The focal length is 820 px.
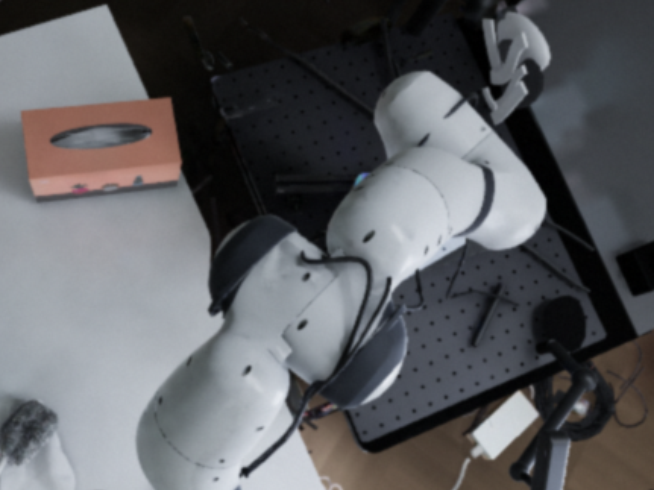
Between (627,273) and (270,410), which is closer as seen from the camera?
(270,410)

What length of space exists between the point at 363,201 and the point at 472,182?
0.173 metres

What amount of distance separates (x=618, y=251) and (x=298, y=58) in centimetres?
67.4

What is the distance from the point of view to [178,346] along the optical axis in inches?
53.43

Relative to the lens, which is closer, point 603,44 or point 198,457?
point 198,457

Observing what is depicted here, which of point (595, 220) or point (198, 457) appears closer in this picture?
point (198, 457)

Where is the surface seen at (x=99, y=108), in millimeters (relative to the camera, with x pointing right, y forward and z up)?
(-364, 1300, 218)

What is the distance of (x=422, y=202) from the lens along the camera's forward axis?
81.8 centimetres

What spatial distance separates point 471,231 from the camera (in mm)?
964

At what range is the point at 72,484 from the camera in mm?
1262

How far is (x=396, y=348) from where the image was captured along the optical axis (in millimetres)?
791

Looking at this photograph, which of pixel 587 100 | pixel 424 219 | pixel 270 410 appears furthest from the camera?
pixel 587 100

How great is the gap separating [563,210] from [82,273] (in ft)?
2.815

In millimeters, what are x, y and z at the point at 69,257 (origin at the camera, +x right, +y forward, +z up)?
(-428, 1351, -20)

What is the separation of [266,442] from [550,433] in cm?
48.6

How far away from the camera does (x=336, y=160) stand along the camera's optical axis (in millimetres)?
1409

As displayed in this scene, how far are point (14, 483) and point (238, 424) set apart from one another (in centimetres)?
66.5

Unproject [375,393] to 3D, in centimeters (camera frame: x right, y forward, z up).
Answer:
(4.7, 79.6, -14.3)

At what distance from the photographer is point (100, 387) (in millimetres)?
1312

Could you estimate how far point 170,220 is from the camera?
1406 mm

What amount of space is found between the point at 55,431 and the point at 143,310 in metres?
0.240

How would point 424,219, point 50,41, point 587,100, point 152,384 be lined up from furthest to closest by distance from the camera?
point 587,100 > point 50,41 > point 152,384 > point 424,219

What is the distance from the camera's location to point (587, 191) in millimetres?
1524
